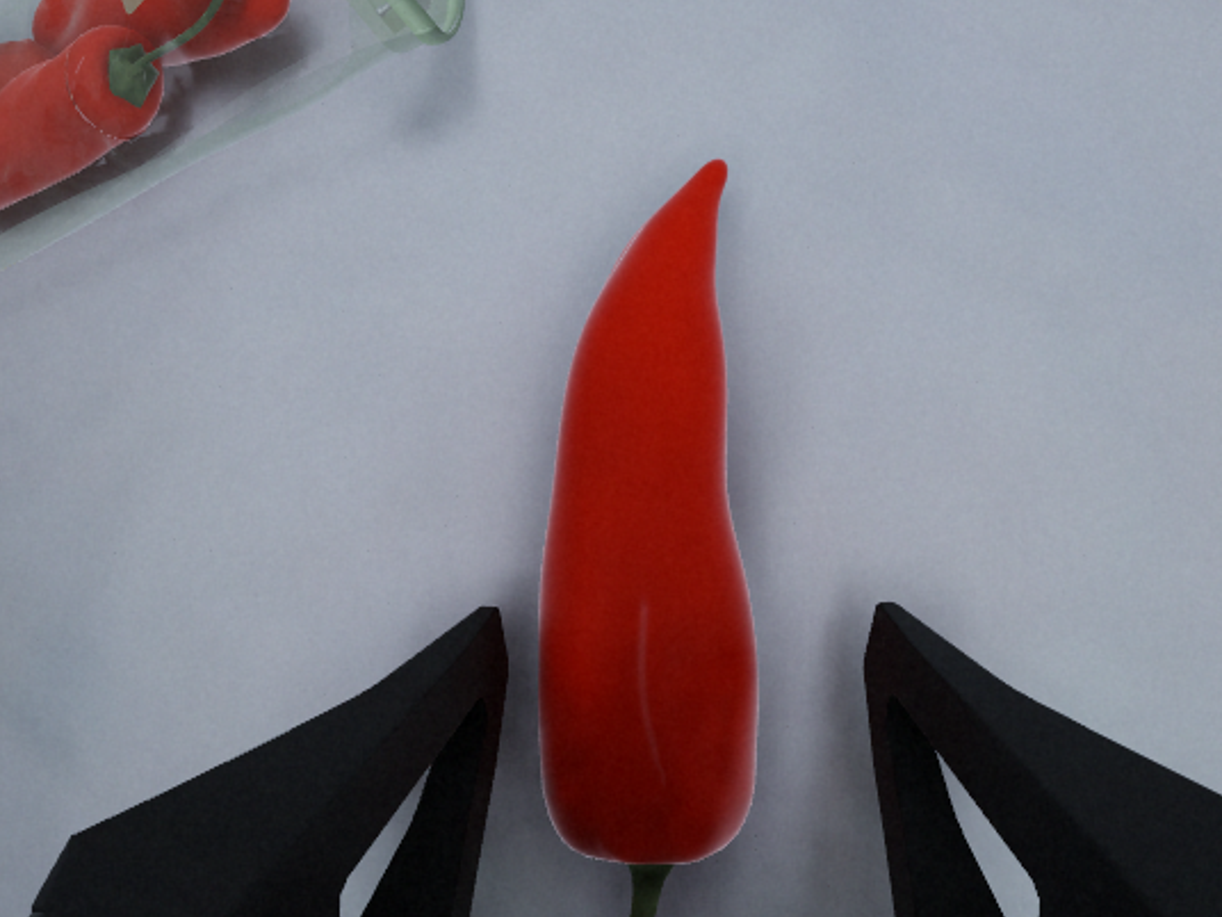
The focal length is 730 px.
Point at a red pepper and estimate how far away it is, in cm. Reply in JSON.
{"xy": [653, 607], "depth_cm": 9.5}
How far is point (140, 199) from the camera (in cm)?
17.1
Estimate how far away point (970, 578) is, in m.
0.14
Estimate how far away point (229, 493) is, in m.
0.14
